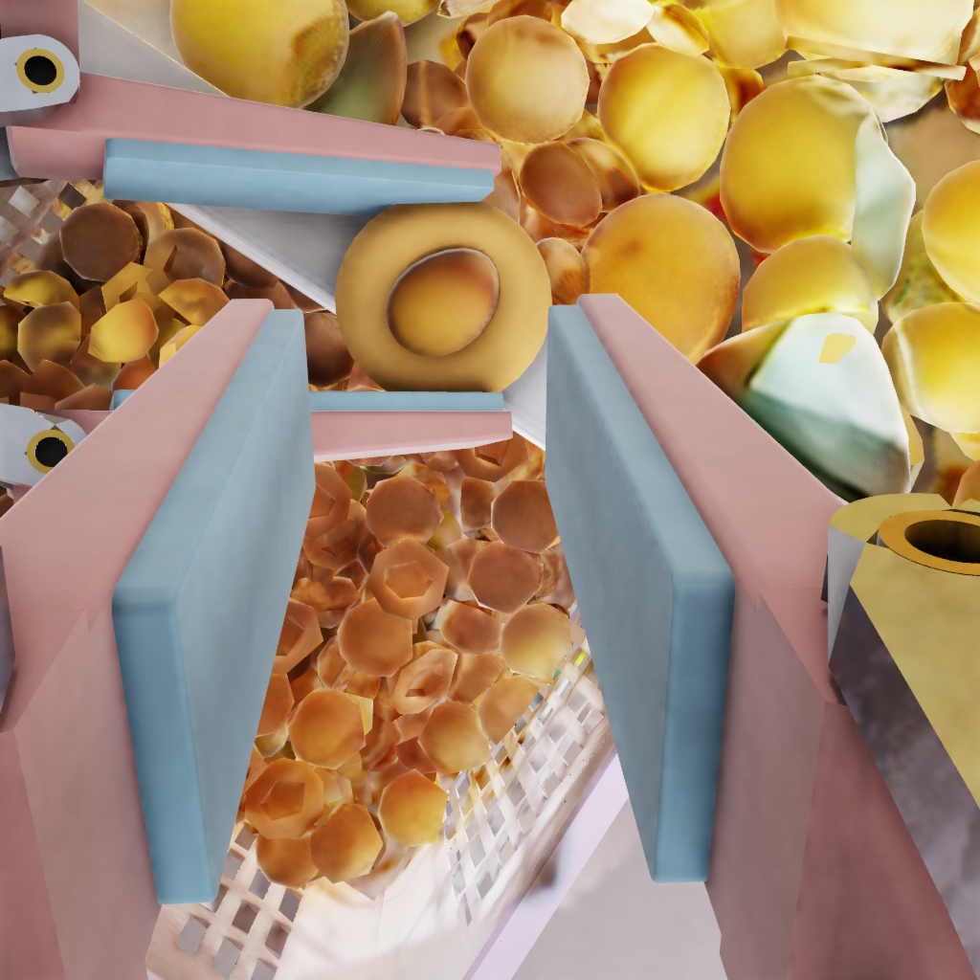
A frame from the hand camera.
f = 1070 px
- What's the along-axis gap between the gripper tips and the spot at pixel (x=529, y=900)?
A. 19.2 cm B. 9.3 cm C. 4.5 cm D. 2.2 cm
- A. 19.2 cm
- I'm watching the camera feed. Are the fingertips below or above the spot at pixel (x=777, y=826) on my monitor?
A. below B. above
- B. above
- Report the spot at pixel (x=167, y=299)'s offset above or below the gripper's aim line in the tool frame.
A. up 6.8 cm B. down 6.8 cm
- B. down 6.8 cm
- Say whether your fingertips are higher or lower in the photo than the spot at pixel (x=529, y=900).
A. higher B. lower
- A. higher
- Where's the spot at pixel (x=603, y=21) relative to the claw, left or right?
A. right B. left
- A. right
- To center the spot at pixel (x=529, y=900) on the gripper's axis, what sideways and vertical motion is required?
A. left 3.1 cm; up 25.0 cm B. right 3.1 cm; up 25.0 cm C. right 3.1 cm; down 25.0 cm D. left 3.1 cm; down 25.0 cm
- C. right 3.1 cm; down 25.0 cm
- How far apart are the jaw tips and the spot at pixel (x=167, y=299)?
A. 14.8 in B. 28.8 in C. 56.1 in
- A. 14.8 in
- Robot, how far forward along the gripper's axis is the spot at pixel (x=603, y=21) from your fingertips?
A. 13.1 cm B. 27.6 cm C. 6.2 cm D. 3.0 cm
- A. 13.1 cm
